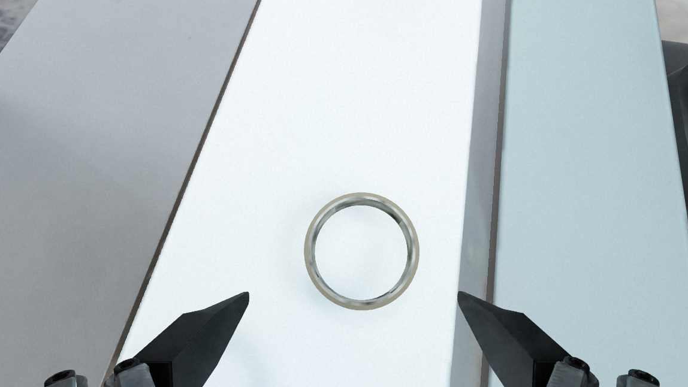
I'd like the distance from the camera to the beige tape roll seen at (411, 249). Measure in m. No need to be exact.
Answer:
0.21 m
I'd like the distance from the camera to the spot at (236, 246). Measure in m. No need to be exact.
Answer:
0.23 m
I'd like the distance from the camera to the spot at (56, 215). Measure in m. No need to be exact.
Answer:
0.25 m
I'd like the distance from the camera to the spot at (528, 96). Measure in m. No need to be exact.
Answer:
0.26 m
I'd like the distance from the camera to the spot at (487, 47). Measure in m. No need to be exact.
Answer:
0.37 m
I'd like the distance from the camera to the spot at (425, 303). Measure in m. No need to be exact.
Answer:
0.22 m
